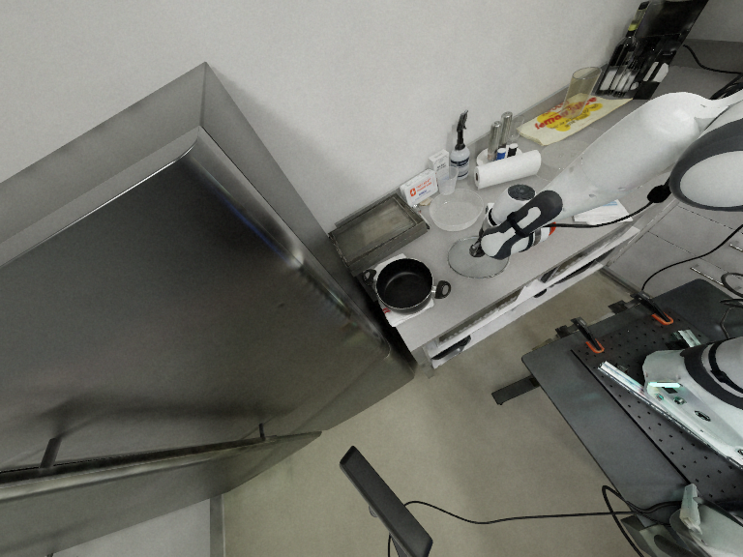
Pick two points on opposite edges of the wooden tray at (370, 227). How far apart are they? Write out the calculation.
Physical span ≈ 42.0 cm
Edge pixels: (339, 249), (405, 210)
Span in the image = √((405 - 339)² + (249 - 210)²) = 77 px
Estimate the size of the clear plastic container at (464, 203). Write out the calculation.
Physical span ≈ 25.8 cm
Edge pixels: (438, 226), (473, 191)
Span in the image = √((473 - 438)² + (226 - 191)²) = 49 px
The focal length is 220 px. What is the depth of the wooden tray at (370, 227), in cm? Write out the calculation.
Depth = focal length × physical span / span in the image = 220 × 42.0 / 77 = 120.0 cm
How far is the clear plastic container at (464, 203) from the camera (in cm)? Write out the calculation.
Depth = focal length × physical span / span in the image = 220 × 25.8 / 49 = 115.8 cm
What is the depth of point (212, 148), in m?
0.258
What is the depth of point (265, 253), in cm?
34.1
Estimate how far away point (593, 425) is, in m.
0.587
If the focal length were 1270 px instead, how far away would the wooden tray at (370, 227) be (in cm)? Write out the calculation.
Depth = focal length × physical span / span in the image = 1270 × 42.0 / 77 = 692.7 cm
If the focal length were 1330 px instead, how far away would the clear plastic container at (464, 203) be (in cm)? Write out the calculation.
Depth = focal length × physical span / span in the image = 1330 × 25.8 / 49 = 700.3 cm
